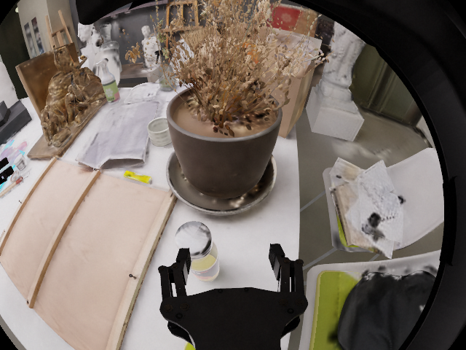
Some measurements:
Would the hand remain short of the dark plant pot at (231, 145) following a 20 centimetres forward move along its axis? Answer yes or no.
no
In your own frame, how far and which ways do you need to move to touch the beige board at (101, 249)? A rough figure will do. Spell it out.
twenty-nine centimetres left / fifteen centimetres down / sixteen centimetres forward
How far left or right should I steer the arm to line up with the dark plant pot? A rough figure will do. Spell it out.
one centimetre right
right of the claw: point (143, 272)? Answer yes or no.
no
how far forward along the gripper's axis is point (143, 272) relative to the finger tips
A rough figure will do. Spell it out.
twelve centimetres
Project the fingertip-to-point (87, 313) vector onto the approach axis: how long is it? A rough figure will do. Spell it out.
three centimetres
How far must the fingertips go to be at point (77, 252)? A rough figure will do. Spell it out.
forty-two centimetres
